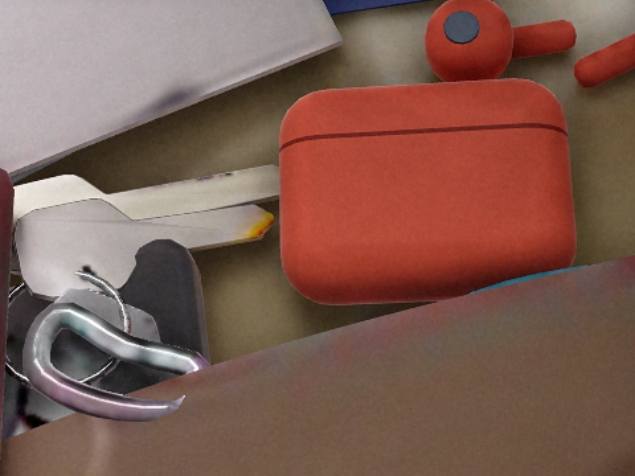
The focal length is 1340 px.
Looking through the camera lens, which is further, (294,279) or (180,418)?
(294,279)

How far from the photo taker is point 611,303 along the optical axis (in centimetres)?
23.1

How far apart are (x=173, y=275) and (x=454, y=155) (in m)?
0.058

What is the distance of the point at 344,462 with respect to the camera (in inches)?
8.93

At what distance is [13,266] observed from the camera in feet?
0.833

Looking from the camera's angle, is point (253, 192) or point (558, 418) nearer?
point (558, 418)

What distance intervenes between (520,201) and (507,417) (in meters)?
0.043

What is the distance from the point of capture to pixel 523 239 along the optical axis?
9.70 inches

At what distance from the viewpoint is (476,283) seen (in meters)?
0.250

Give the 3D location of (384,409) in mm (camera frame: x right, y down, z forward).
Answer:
(11, 29, 229)

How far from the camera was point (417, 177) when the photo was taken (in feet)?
0.826

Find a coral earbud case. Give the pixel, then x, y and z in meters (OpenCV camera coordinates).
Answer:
(414, 184), at (0.018, -0.010, 0.251)

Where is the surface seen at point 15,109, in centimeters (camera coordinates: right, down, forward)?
(-6.0, -2.6, 26.5)

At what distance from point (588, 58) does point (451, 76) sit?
0.028 m

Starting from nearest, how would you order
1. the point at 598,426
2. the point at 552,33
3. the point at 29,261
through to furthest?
the point at 598,426 → the point at 29,261 → the point at 552,33

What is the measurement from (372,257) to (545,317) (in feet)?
0.115

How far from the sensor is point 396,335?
0.234 m

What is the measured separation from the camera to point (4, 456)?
23.6 cm
